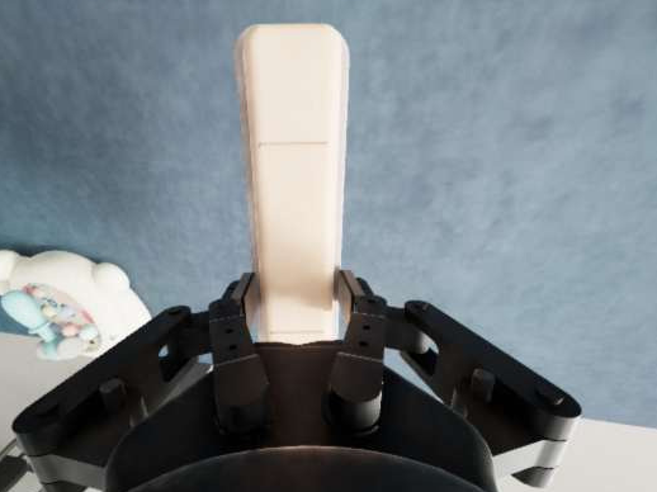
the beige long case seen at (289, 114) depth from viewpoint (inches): 4.5
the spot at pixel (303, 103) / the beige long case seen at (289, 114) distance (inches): 0.3
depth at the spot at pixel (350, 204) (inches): 10.9
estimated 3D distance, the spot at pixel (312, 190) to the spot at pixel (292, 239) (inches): 1.0
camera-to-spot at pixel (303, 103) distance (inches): 4.5
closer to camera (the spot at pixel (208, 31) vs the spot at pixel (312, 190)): spot at pixel (312, 190)
